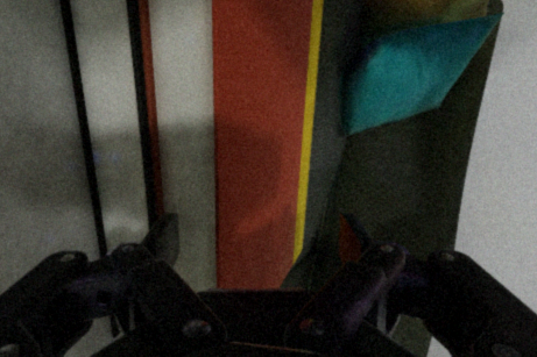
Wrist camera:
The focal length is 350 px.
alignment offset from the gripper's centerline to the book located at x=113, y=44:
left 72 mm and up 90 mm
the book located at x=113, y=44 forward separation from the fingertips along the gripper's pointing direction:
9 mm
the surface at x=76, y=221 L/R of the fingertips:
left
